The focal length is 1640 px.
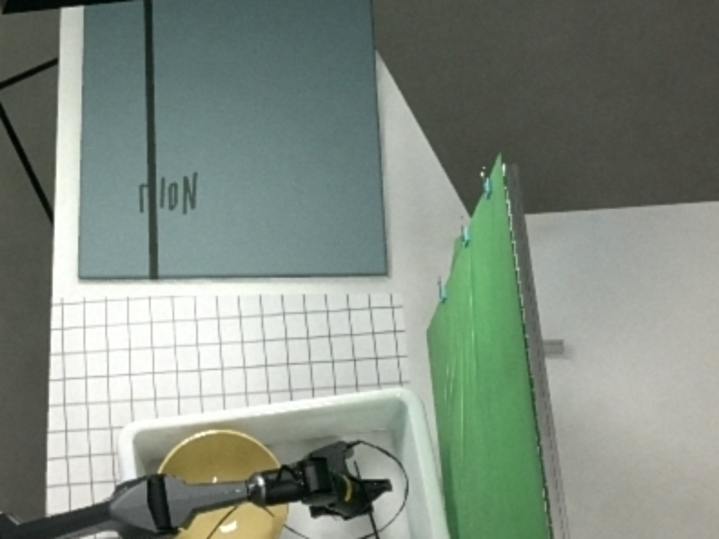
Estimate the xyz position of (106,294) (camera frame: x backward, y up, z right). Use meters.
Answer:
(-2.924, -0.046, -0.455)

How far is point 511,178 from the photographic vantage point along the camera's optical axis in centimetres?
221.3

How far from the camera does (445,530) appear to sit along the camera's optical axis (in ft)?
8.778

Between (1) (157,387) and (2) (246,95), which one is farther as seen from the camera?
(2) (246,95)

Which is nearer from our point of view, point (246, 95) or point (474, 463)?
point (474, 463)

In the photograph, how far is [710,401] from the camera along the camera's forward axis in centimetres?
294.7

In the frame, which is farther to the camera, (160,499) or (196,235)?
(196,235)

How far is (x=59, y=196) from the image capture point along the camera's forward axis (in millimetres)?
2983

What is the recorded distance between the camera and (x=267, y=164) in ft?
9.907

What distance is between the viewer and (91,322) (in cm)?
290.3

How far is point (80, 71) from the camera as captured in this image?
3077 mm

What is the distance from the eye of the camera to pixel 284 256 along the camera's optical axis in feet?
9.704

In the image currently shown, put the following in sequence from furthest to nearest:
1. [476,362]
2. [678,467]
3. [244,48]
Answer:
[244,48] > [678,467] > [476,362]

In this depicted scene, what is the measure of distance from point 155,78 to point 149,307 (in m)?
0.452

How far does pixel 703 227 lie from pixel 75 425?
1.200 meters

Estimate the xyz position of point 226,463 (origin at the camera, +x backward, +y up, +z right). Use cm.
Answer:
(-271.6, -32.1, -22.1)

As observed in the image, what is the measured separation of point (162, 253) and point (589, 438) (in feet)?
2.688

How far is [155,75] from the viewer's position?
10.059 ft

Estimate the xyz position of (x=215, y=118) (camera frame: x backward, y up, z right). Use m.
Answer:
(-3.044, 0.282, -0.270)

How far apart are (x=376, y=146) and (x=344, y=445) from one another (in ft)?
2.019

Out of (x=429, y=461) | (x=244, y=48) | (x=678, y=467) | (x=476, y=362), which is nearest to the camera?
(x=476, y=362)

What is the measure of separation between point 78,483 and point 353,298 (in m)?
0.587

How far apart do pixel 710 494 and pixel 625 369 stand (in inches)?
10.08
